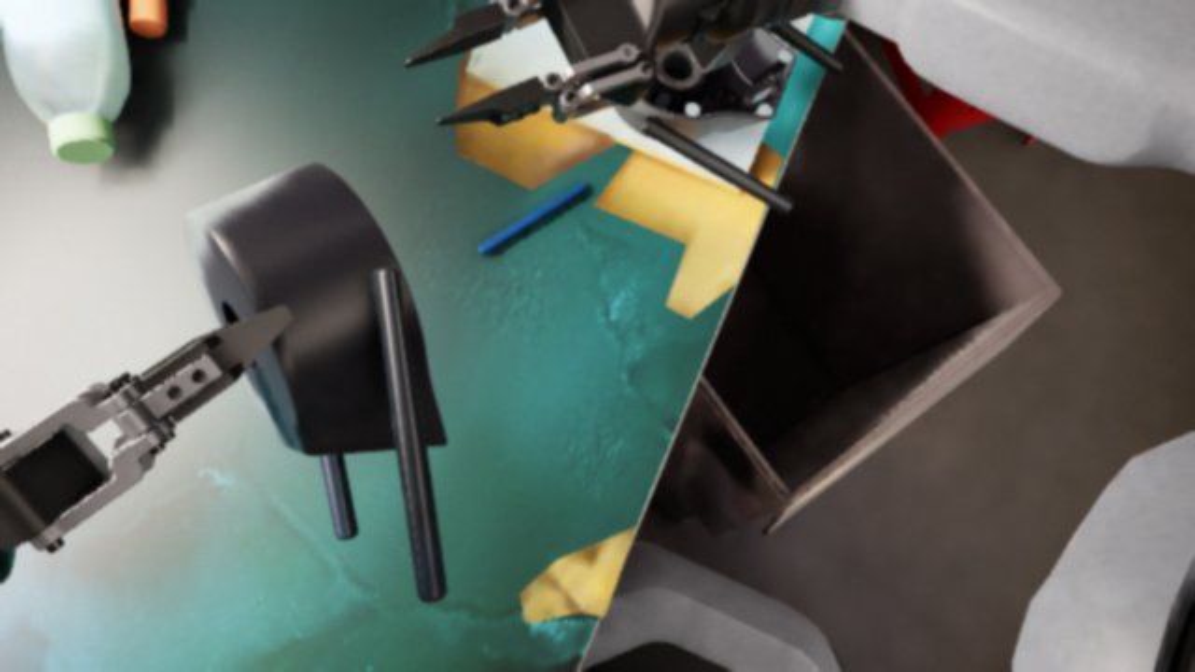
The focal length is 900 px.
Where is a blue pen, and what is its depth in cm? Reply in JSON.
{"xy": [503, 236], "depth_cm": 71.7}
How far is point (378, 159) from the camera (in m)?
0.731
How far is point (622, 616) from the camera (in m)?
1.098
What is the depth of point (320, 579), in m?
0.651
